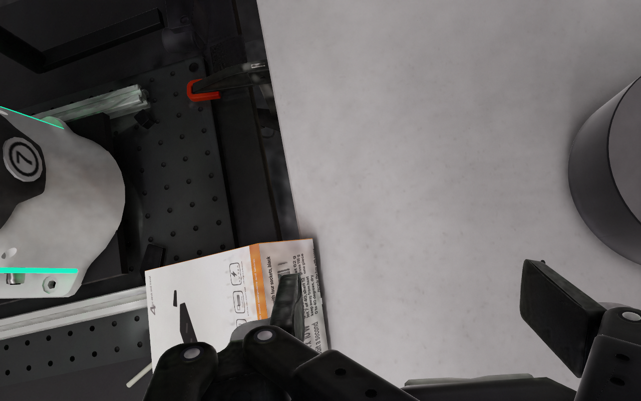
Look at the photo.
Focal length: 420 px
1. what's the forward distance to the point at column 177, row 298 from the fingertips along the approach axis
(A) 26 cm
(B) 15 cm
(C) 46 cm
(B) 15 cm
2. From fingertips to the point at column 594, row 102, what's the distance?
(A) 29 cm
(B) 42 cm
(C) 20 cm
(C) 20 cm
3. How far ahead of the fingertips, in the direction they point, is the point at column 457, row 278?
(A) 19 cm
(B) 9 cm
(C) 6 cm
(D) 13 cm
(B) 9 cm
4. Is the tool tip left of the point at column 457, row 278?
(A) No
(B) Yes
(B) Yes
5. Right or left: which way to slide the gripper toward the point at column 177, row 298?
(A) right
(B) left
(B) left
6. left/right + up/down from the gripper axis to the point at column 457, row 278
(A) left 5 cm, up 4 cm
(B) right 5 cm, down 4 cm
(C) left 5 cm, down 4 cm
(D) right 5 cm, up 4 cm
(B) right 5 cm, down 4 cm
